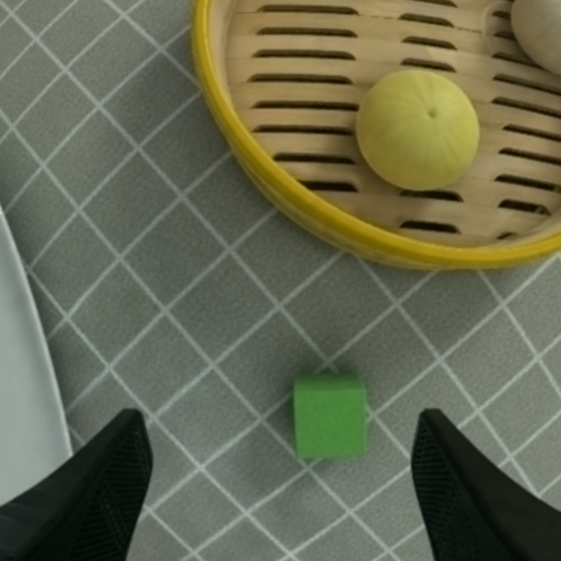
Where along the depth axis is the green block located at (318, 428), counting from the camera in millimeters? 202 mm.
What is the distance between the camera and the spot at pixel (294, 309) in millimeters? 235 mm.
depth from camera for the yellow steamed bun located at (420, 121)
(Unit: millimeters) 168 mm.
